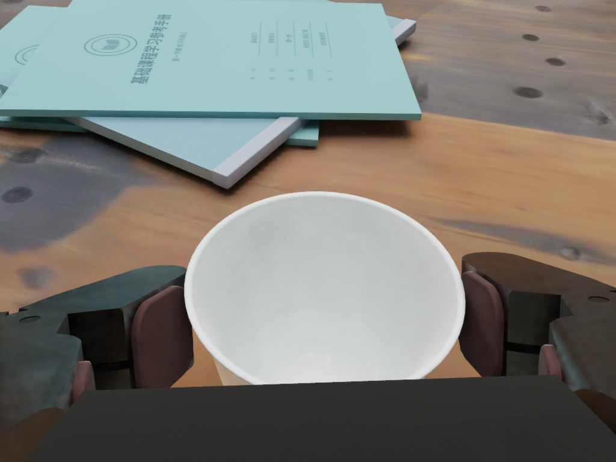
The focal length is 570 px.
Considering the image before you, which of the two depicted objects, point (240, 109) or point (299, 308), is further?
point (240, 109)

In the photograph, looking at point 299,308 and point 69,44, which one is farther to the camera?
point 69,44

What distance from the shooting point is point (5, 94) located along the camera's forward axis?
398 millimetres

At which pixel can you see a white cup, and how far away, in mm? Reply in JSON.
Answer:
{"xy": [355, 313], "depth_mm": 240}

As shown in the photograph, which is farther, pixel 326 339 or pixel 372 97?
pixel 372 97

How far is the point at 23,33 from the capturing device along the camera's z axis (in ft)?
1.660

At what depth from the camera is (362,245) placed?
8.78 inches

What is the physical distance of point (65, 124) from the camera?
0.398 meters

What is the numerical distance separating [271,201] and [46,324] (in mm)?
96

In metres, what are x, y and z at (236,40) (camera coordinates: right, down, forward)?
(-0.060, -0.160, 0.478)

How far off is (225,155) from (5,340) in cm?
24.3

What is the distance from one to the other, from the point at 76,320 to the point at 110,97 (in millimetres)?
284

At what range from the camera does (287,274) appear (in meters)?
0.232

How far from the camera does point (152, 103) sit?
395 millimetres

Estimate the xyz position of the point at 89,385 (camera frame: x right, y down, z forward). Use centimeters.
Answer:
(-4.5, 3.2, 11.8)

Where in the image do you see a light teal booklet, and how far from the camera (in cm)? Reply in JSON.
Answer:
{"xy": [256, 74], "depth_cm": 43.4}

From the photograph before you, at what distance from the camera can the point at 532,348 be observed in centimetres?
16.2

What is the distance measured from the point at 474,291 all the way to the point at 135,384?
0.105m

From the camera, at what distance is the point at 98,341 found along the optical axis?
155 millimetres

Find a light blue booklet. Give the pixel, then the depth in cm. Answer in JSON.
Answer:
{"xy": [199, 151], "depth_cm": 36.3}
